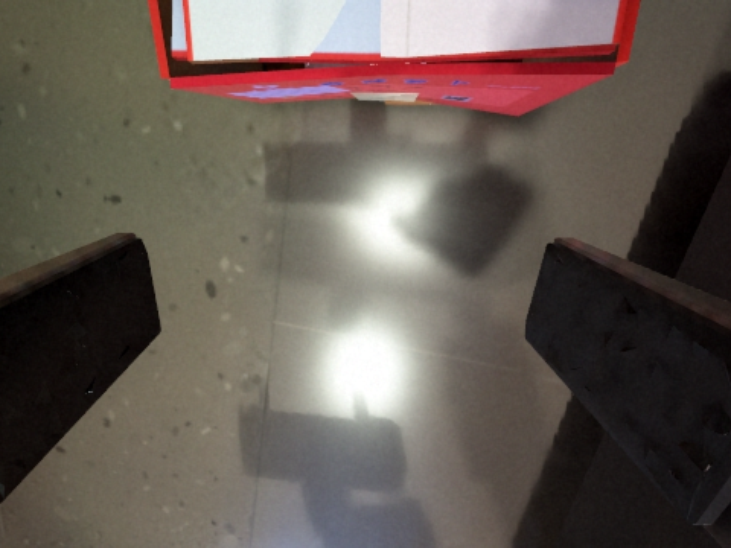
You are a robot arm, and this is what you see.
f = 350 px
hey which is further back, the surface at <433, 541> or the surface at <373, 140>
The surface at <433, 541>, I'd say.
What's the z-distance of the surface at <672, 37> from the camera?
Estimated at 269 millimetres.
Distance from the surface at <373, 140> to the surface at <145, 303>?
Close to 259 millimetres.
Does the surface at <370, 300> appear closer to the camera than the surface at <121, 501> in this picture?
yes
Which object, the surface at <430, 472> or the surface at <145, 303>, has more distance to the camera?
The surface at <430, 472> is the more distant one.
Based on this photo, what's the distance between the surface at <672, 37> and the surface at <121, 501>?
~735 millimetres
